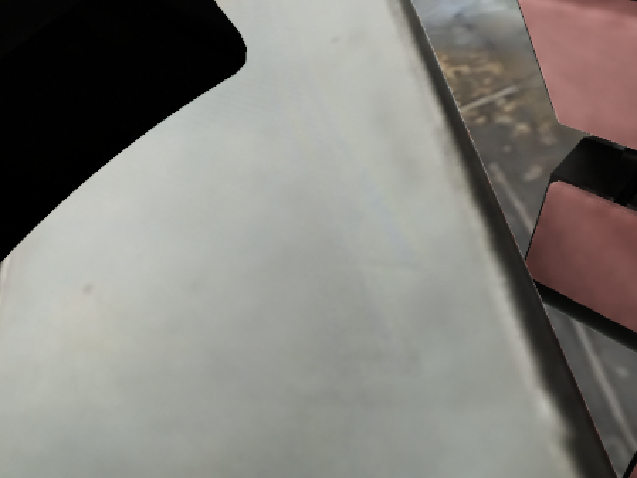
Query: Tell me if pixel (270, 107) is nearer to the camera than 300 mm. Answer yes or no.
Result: yes
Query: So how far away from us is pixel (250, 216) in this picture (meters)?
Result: approx. 0.111 m
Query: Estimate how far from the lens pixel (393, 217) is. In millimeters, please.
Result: approx. 100 mm
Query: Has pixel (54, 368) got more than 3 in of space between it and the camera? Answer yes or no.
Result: yes
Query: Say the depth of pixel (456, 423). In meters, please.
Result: approx. 0.078 m
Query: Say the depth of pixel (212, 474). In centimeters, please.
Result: approx. 8.5 cm
